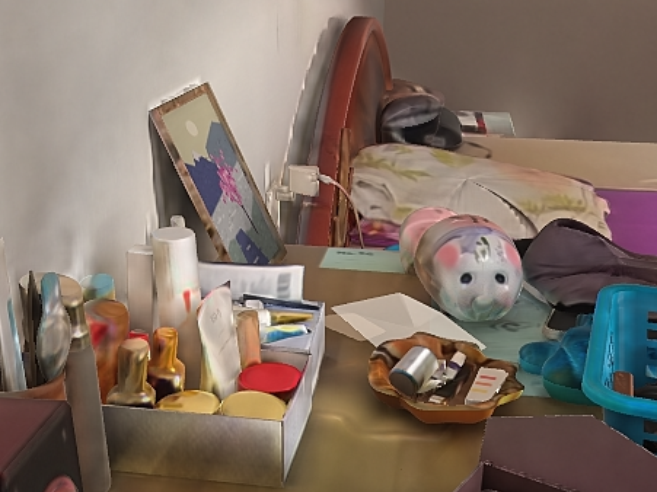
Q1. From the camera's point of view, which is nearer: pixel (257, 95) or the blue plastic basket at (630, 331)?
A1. The blue plastic basket at (630, 331)

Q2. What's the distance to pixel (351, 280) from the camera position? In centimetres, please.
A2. About 119.5 cm

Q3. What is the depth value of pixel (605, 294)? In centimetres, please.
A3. About 80.7 cm

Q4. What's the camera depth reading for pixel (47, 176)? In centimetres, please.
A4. About 77.1 cm

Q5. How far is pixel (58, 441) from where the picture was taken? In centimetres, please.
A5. About 54.9 cm

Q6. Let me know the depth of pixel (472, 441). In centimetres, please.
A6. About 81.1 cm

